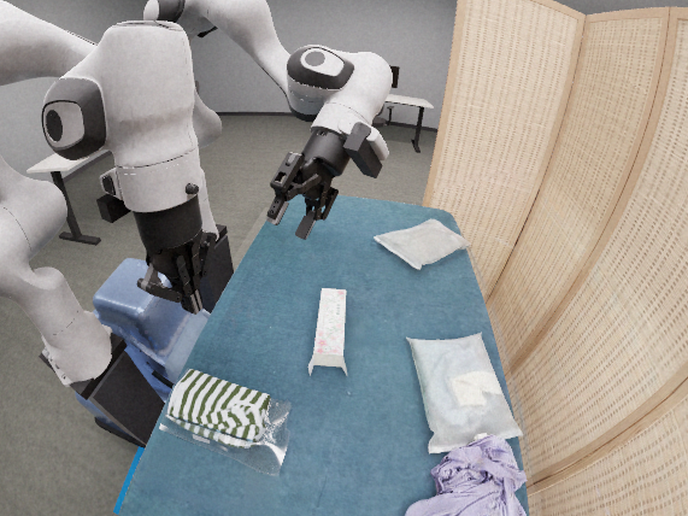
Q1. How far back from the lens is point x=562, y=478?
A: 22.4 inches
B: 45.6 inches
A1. A

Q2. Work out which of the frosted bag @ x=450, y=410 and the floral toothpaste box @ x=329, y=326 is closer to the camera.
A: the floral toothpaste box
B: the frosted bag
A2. B

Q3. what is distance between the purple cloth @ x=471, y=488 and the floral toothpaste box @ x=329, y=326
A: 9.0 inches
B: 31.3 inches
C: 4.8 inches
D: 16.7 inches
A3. D

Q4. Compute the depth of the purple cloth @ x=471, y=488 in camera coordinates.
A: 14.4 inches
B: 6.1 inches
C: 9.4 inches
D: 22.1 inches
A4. A

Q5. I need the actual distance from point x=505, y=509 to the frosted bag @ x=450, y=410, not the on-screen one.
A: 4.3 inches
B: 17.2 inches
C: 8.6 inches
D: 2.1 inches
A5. C

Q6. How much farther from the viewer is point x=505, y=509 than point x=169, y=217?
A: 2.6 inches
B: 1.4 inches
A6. A

